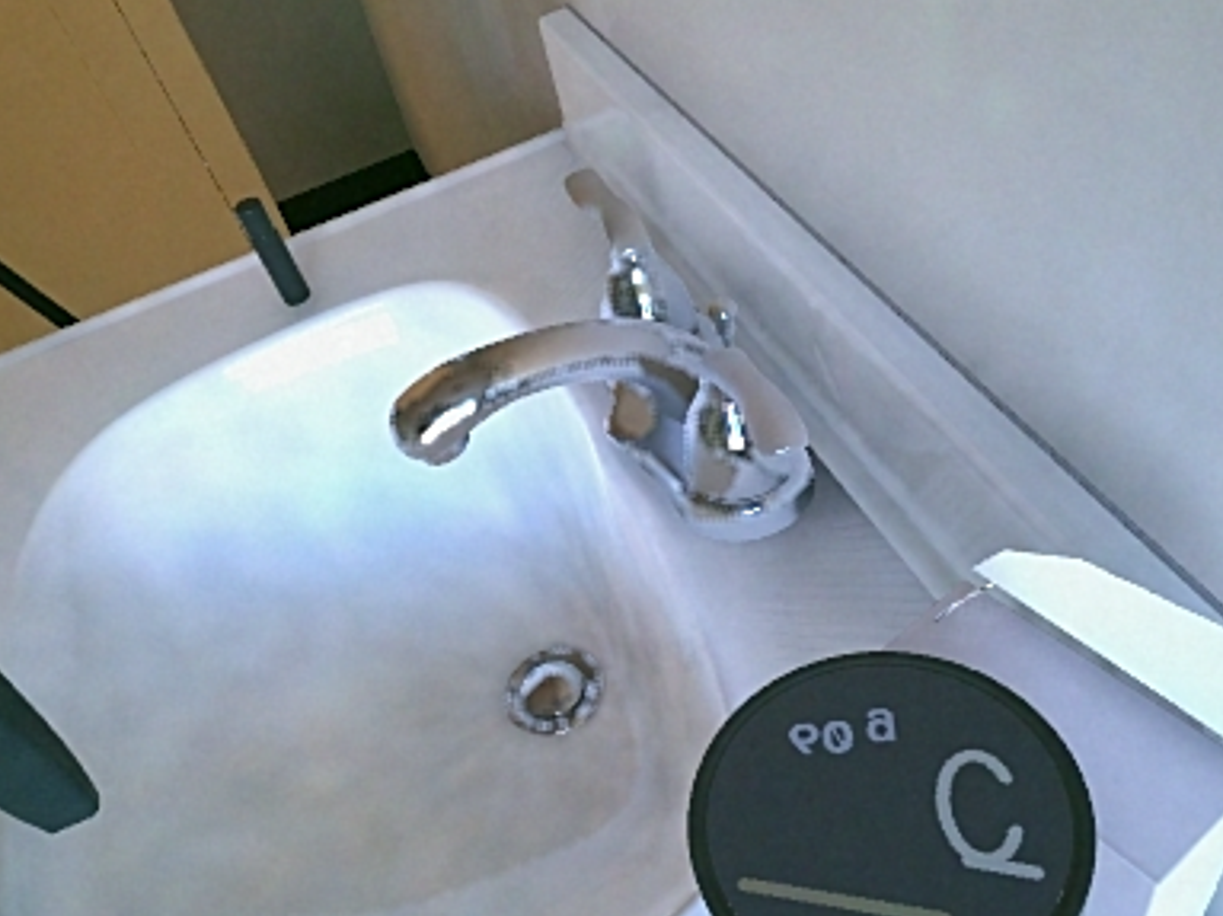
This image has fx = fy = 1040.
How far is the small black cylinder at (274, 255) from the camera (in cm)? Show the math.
Actual size ≈ 6.4 cm
Opposite edges: (244, 198), (300, 303)
Size in the image = sqrt((300 - 244)^2 + (303 - 198)^2) = 119 px
Distance = focal length * actual size / size in the image = 1040 * 6.4 / 119 = 55.9 cm
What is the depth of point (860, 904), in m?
0.189
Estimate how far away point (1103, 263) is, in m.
0.262
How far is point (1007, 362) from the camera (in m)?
0.324
